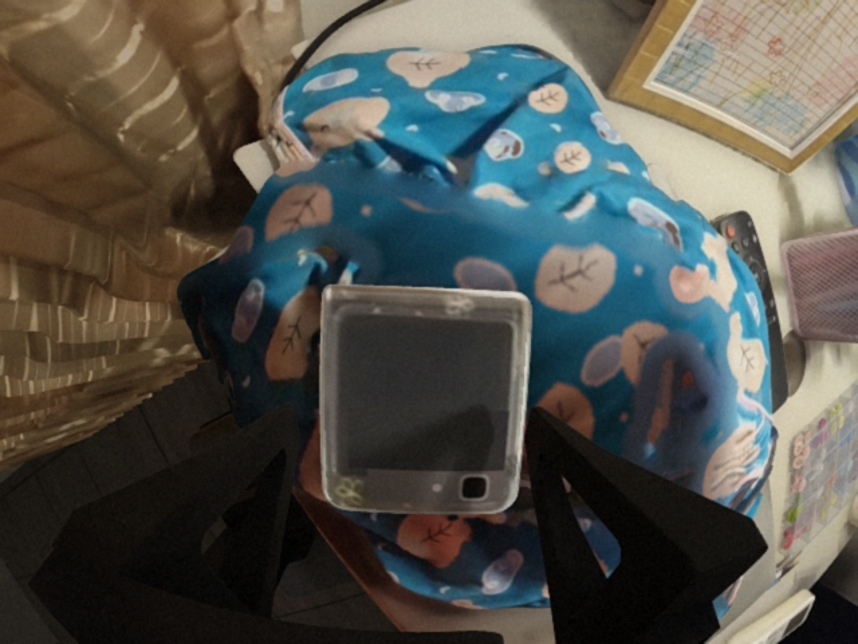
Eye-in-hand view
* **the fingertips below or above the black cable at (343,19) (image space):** below
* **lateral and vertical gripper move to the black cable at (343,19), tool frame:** left by 4.3 centimeters, then up by 16.0 centimeters
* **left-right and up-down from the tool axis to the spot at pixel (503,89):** right by 4.6 centimeters, then up by 10.8 centimeters
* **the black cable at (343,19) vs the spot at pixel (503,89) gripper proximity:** the spot at pixel (503,89)
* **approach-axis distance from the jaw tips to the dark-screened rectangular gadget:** 1.9 centimeters
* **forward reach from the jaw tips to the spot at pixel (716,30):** 8.8 centimeters
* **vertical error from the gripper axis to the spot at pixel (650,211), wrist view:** up by 5.5 centimeters
